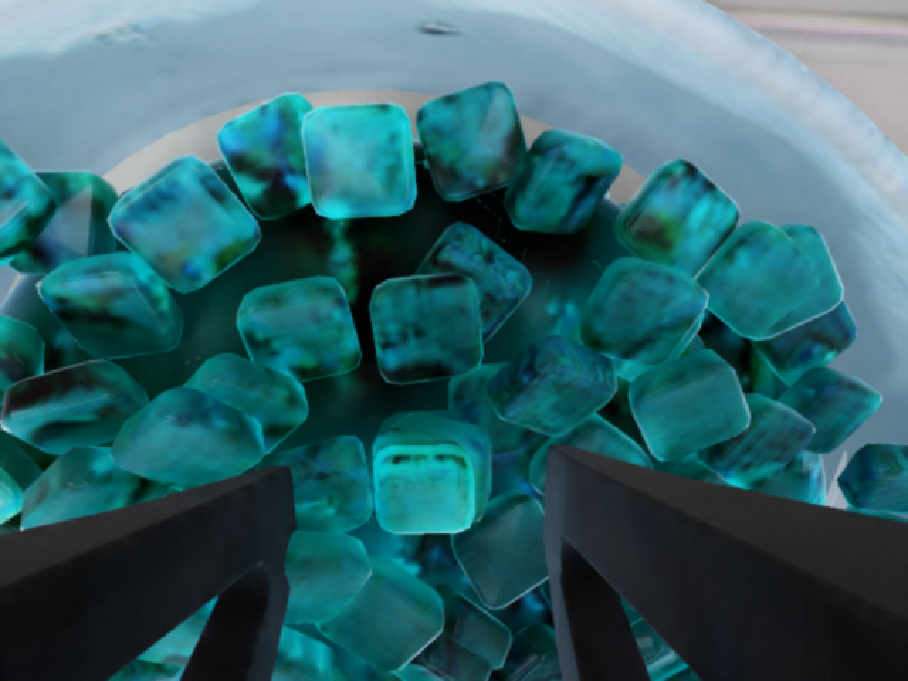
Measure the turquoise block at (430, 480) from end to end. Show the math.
True span ≈ 1.5 cm
Opposite edges: (373, 480), (473, 480)
Apparent span = 473 − 373 = 100 px
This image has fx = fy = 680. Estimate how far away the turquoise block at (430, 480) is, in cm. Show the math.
Depth = focal length × true span ÷ apparent span = 680 × 1.5 ÷ 100 = 10.2 cm
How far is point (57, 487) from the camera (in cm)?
8.9
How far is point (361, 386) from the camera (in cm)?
11.0
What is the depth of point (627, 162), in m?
0.15
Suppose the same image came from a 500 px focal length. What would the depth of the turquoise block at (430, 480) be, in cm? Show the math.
Depth = focal length × true span ÷ apparent span = 500 × 1.5 ÷ 100 = 7.5 cm
